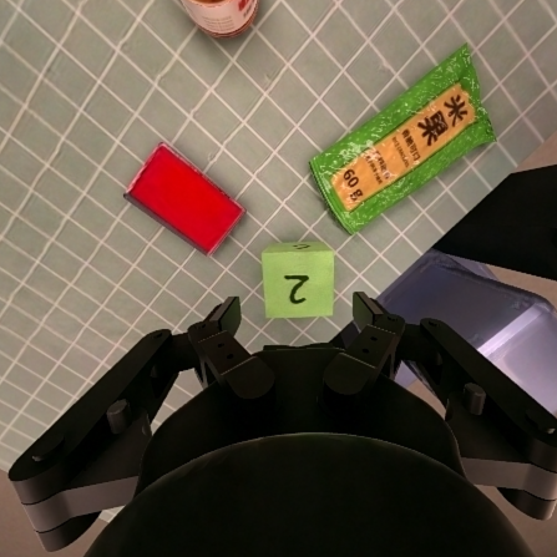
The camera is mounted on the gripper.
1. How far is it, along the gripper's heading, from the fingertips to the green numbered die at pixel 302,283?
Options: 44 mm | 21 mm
44 mm
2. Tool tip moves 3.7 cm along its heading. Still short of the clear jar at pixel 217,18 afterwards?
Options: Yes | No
Yes
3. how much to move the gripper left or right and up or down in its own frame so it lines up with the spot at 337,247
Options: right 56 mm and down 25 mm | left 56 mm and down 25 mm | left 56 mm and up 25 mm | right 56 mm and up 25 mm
right 56 mm and up 25 mm
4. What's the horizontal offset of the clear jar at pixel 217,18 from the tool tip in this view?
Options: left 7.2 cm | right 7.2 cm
left 7.2 cm
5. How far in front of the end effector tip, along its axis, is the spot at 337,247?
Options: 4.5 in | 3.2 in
4.5 in
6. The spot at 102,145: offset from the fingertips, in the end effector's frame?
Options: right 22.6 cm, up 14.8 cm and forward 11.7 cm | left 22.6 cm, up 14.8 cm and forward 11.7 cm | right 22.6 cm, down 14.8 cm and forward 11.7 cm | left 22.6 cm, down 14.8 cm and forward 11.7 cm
left 22.6 cm, up 14.8 cm and forward 11.7 cm
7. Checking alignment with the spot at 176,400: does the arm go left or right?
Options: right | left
left
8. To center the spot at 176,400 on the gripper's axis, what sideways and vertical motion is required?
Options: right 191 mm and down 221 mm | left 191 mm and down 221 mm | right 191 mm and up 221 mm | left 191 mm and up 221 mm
left 191 mm and down 221 mm
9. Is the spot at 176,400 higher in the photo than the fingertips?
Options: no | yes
no
